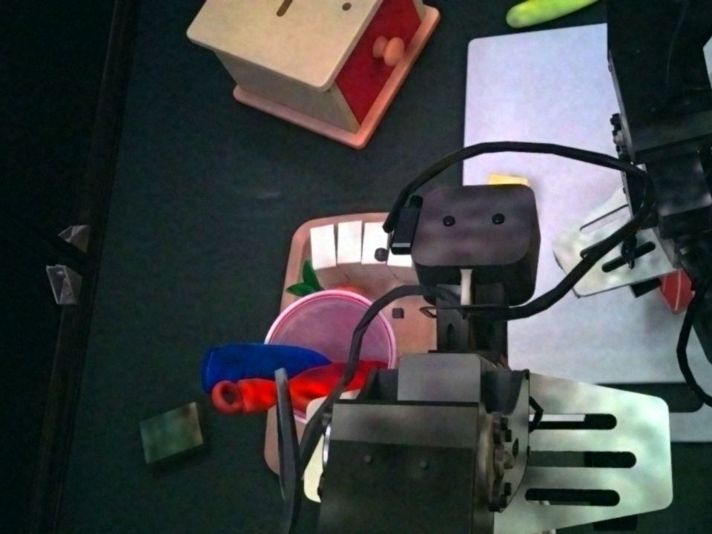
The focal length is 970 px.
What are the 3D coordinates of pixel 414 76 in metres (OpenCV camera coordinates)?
(0.053, -0.173, 0.880)

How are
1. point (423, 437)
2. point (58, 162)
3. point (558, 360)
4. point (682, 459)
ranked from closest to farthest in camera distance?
point (423, 437), point (682, 459), point (558, 360), point (58, 162)

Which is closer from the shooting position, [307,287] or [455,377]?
[455,377]

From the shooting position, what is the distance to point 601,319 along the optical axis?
0.739 m

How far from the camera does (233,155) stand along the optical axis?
906 millimetres

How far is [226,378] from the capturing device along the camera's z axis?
647 mm

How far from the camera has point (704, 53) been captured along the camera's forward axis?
772 mm

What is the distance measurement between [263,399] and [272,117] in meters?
0.346

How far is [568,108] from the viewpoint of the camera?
0.813 meters

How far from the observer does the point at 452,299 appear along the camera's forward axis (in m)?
0.381

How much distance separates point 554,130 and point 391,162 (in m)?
0.142

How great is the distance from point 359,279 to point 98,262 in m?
0.257

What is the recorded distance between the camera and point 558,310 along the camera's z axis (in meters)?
0.751

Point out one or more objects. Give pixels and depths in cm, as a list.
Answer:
- orange toy leafy produce (312, 281): 73.9 cm
- red utensil (259, 400): 64.7 cm

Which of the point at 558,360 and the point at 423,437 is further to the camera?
the point at 558,360

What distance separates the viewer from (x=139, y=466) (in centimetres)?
81.6

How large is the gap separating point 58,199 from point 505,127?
1.342 feet

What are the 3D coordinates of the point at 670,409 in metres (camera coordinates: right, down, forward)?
(0.229, 0.103, 0.707)
